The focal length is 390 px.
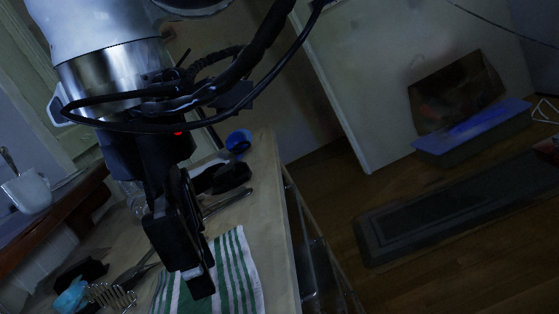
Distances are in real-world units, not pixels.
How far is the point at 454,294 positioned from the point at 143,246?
3.849 feet

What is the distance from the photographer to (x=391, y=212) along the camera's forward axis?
7.048 ft

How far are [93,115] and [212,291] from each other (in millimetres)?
184

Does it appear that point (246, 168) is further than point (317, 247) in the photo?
No

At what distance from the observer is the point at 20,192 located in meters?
0.92

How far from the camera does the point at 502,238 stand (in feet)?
5.23

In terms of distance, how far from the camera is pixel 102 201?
3.946 feet

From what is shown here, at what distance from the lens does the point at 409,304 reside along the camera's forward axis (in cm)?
152.4

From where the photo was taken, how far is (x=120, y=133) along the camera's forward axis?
11.95 inches

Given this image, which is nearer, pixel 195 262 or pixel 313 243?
pixel 195 262

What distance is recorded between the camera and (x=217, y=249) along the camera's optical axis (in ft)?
2.17

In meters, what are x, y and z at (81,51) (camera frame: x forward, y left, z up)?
(0.281, 0.143, 0.076)

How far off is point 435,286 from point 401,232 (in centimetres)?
42.4

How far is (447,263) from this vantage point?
63.67 inches

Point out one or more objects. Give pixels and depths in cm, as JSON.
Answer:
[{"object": "potato masher", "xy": [117, 285], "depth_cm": 61.7}, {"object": "mug", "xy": [30, 192], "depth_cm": 93.3}]

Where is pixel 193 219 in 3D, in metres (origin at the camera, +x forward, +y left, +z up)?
(0.341, 0.075, -0.054)

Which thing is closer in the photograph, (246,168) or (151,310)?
(151,310)

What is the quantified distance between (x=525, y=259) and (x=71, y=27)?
1652mm
